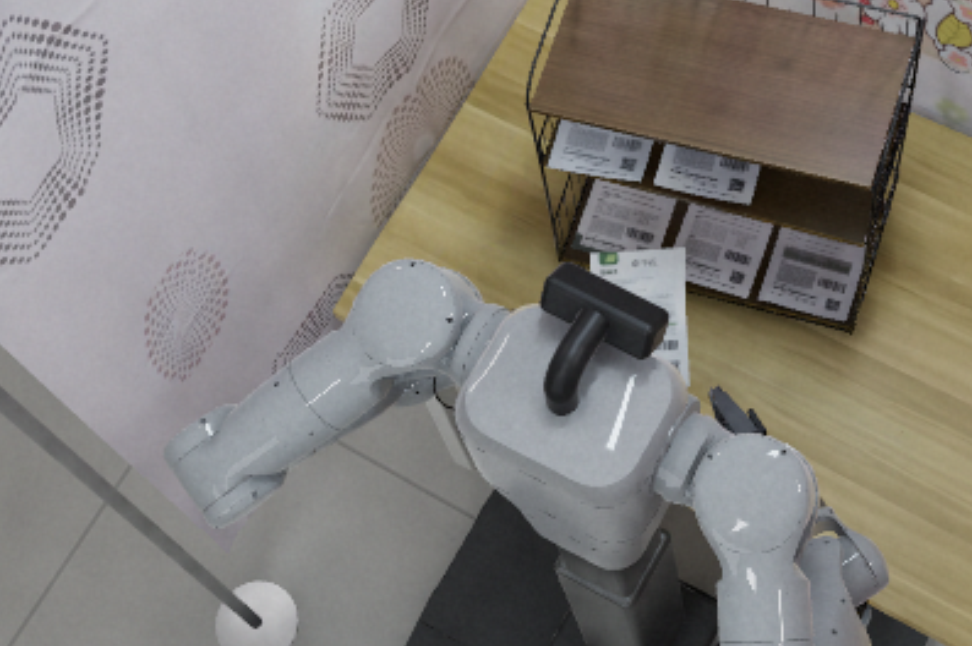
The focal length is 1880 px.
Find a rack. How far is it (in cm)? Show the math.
Position in the image: (608, 64)
Edge pixels: (526, 87), (898, 178)
Span in pixels = sqrt((898 - 526)^2 + (178 - 87)^2) = 383 px
Actual span ≈ 42.8 cm
Distance from the camera = focal length * actual span / span in pixels = 1880 * 42.8 / 383 = 210.1 cm
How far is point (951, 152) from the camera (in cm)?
246.0
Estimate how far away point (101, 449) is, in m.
3.28
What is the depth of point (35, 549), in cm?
323.3
